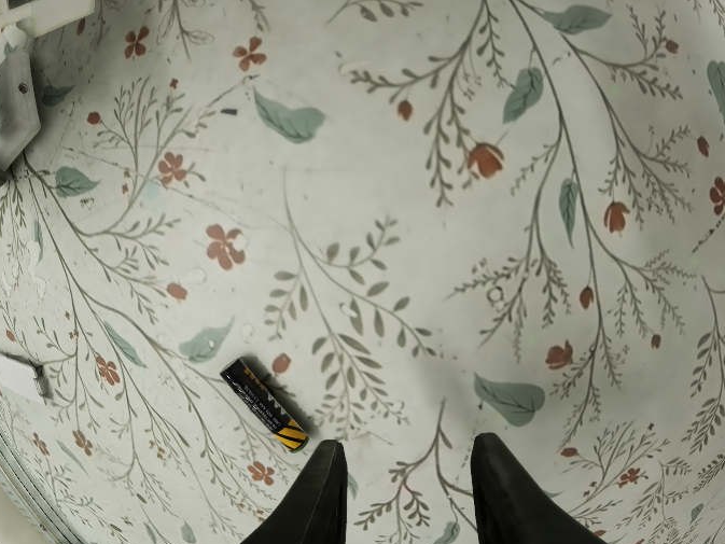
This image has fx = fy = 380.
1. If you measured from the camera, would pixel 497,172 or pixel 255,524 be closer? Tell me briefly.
Pixel 497,172 and pixel 255,524 differ in depth, and the closer of them is pixel 497,172.
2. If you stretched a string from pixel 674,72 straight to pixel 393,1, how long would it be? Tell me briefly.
The distance of pixel 674,72 from pixel 393,1 is about 11.2 cm.
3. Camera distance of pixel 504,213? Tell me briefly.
Looking through the camera, pixel 504,213 is about 11.7 cm away.
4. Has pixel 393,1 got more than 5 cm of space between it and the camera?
yes
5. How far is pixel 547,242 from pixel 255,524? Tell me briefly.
Going straight from pixel 547,242 to pixel 255,524 covers 19.4 cm.
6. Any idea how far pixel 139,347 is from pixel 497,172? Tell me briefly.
The actual distance between pixel 139,347 and pixel 497,172 is close to 15.9 cm.
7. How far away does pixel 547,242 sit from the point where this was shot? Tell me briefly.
In this image, the depth of pixel 547,242 is roughly 11.7 cm.
